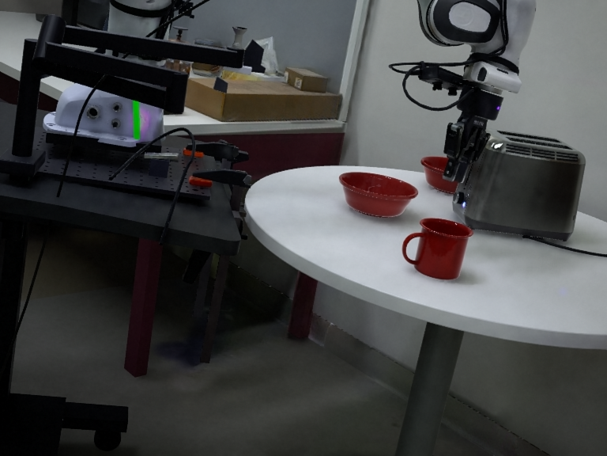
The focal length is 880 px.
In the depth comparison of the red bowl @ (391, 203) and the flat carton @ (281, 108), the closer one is the red bowl.
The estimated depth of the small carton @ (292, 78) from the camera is 8.8 ft.
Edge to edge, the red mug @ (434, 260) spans 0.3 ft.
